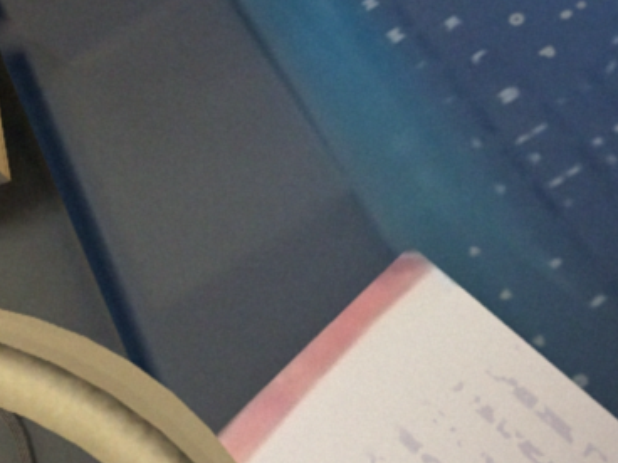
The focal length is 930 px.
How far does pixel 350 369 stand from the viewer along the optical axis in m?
0.27

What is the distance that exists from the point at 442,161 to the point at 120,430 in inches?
8.91

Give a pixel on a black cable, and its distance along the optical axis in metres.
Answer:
(24, 452), 0.335 metres

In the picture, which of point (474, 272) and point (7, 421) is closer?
point (474, 272)

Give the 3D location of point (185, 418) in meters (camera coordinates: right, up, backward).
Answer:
(-0.013, -0.019, -0.097)

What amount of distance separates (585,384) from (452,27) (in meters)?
0.13

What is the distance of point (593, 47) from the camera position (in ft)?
0.98

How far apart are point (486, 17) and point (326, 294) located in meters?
0.11

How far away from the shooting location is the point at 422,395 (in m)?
0.26

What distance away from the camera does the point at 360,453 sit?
260 millimetres

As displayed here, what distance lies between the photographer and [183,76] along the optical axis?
344mm

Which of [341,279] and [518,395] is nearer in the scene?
[518,395]

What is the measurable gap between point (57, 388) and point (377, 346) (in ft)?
0.63

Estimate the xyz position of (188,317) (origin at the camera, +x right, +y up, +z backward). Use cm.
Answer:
(-3.9, -2.8, -30.2)

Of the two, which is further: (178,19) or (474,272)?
(178,19)

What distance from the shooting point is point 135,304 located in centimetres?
31.0

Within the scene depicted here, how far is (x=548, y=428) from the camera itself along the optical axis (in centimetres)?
24.7

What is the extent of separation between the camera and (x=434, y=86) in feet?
1.02
